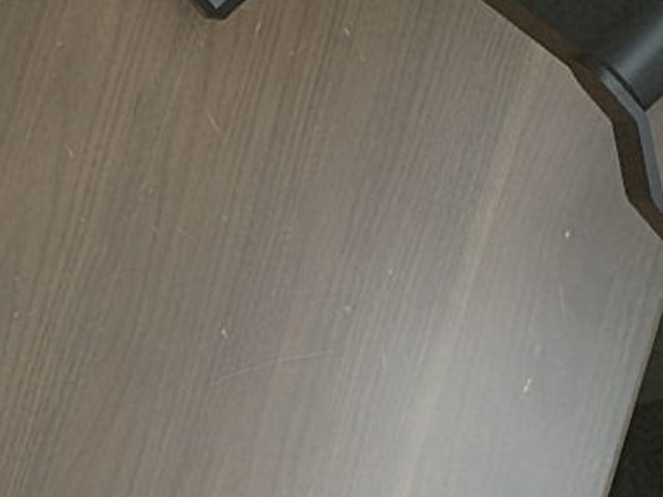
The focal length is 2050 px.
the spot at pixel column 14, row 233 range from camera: 1.22 m.
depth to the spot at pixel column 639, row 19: 0.87 m.
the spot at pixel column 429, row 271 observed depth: 1.22 m.
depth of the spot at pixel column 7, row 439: 1.21 m.
